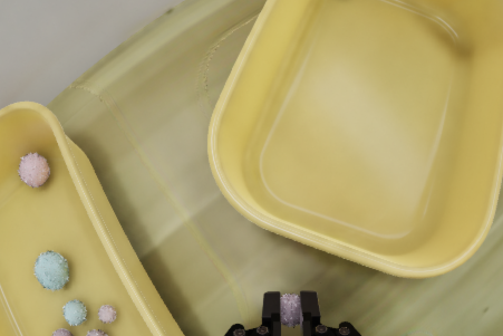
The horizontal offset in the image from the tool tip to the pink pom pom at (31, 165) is 19.4 centimeters left.
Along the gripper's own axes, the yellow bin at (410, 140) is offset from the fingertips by 9.2 centimeters right, 5.3 centimeters up and 10.5 centimeters forward.
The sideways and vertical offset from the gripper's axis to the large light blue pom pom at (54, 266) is 16.4 centimeters left and 1.2 centimeters down.
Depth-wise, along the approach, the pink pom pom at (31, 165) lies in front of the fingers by 7.7 centimeters.
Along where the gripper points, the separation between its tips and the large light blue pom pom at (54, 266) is 3.4 centimeters.
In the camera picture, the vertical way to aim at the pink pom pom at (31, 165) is up.
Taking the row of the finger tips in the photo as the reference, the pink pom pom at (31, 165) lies above it.
